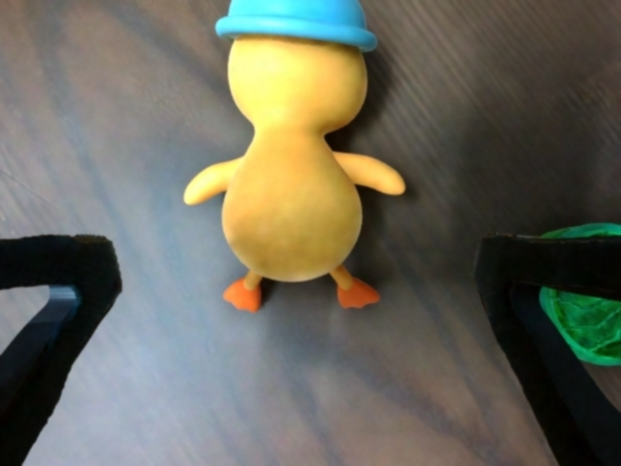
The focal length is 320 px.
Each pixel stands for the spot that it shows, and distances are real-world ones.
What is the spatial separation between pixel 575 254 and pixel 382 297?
9.0cm

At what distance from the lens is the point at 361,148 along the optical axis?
0.454 feet

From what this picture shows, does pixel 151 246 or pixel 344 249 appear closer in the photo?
pixel 344 249

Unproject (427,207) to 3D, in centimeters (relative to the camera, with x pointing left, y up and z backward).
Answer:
(-5.1, 1.1, -13.7)

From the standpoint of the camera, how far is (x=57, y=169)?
0.136 m

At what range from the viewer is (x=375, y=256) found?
0.445 ft

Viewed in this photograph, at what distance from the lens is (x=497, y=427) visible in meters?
0.132

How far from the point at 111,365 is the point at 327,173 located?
0.120 metres

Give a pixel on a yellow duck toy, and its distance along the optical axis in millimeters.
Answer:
(294,202), 86 millimeters

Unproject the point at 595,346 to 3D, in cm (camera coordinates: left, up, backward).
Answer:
(-9.9, -3.9, -10.9)

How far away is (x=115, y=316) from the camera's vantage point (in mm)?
133

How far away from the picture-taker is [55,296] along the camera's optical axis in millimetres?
66

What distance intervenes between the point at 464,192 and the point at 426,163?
0.82 inches

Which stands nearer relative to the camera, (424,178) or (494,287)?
(494,287)

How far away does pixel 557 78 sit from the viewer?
0.464 feet

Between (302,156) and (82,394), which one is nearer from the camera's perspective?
(302,156)

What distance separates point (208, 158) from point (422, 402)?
13.8cm

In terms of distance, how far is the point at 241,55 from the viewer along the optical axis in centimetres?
10.0
